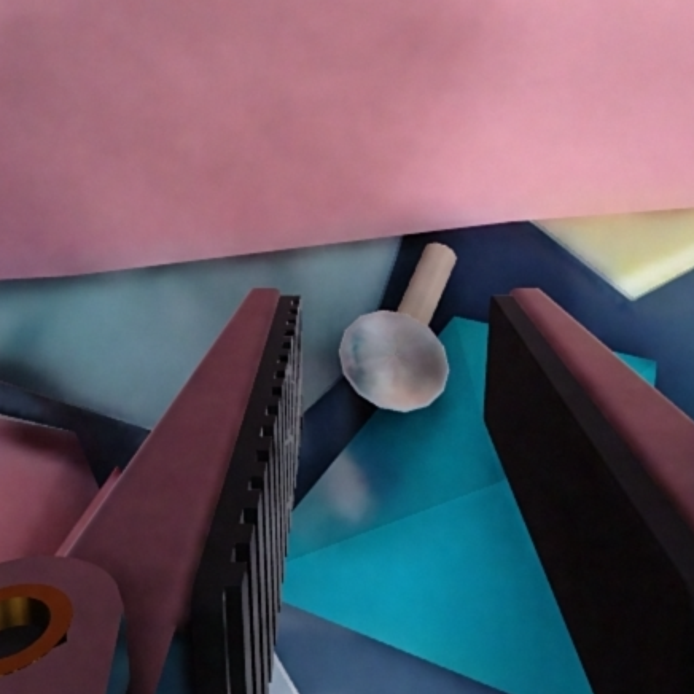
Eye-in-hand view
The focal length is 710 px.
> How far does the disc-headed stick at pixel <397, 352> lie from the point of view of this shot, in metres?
0.11
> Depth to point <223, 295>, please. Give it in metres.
0.13
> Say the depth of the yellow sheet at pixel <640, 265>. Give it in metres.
0.13
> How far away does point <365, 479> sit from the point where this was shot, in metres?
0.12
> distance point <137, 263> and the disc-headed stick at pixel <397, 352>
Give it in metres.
0.05
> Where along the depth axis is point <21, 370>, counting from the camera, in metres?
0.13
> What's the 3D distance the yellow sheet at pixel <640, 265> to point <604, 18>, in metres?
0.05
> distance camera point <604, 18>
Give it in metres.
0.13
